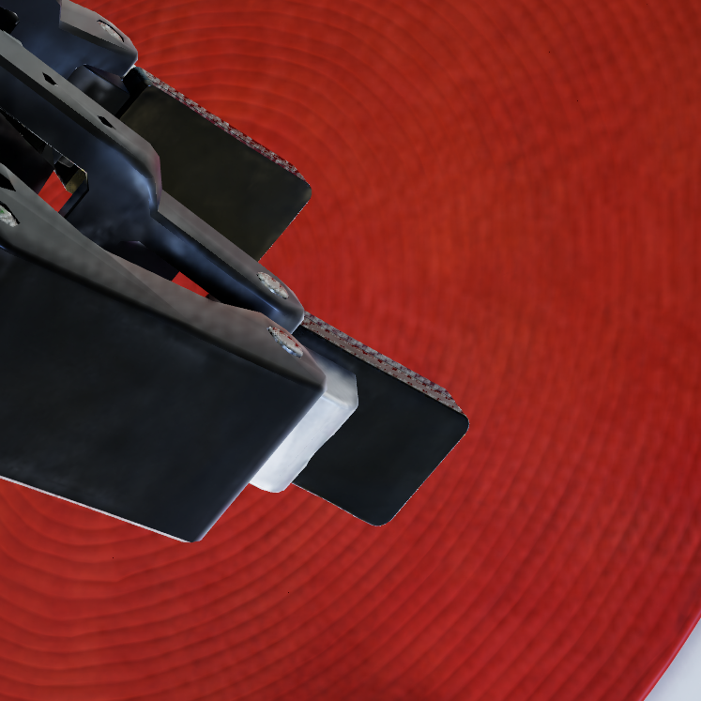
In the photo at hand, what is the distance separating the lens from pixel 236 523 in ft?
1.960

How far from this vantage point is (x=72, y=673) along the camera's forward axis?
1.978ft

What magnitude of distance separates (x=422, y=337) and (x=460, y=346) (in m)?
0.011

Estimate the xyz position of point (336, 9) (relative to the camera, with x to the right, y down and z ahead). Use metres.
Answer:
(-0.004, -0.097, 0.646)

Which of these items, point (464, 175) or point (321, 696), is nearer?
point (321, 696)

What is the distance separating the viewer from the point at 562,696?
0.540 m

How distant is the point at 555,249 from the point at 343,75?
0.295 ft

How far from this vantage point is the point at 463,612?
559mm

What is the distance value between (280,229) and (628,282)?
0.215 metres

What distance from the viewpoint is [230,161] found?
36.3 centimetres

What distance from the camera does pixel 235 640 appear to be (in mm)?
585

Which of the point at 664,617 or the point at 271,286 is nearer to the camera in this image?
the point at 271,286

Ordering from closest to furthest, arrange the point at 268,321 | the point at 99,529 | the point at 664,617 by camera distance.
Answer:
1. the point at 268,321
2. the point at 664,617
3. the point at 99,529

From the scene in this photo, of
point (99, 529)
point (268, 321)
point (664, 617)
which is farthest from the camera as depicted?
point (99, 529)

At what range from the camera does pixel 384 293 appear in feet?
1.980

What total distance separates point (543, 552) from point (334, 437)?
0.248 m

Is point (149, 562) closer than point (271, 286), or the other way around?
point (271, 286)

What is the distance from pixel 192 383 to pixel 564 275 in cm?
32.8

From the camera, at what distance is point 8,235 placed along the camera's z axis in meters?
0.239

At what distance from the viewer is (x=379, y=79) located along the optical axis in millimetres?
630

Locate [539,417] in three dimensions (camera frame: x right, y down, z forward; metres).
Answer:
(0.047, 0.017, 0.570)

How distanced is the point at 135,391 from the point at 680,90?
35.2 centimetres

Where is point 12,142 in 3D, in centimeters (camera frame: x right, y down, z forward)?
(-4.2, -2.6, 28.2)
